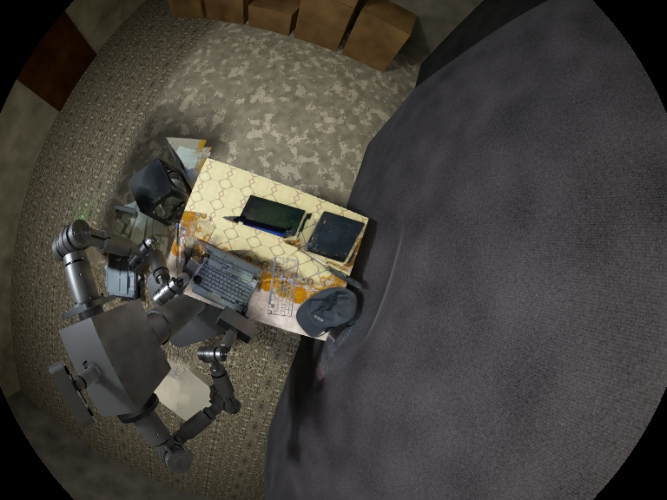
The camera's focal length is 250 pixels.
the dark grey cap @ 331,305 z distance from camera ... 1102 mm
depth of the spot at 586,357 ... 228 mm
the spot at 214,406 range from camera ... 740 mm
